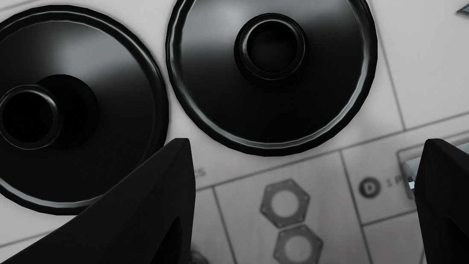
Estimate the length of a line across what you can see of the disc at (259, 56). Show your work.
True size ≈ 7.5 cm
Opposite edges: (165, 56), (377, 56)
Apparent size = 377 - 165 = 212 px
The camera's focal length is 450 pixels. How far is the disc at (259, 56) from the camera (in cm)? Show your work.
Distance from the camera = focal length * true size / apparent size = 450 * 7.5 / 212 = 15.9 cm
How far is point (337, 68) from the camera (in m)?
0.160
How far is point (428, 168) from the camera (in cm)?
8.4
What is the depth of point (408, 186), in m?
0.164
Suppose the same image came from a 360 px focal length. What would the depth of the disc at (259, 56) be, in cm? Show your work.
Distance from the camera = focal length * true size / apparent size = 360 * 7.5 / 212 = 12.7 cm
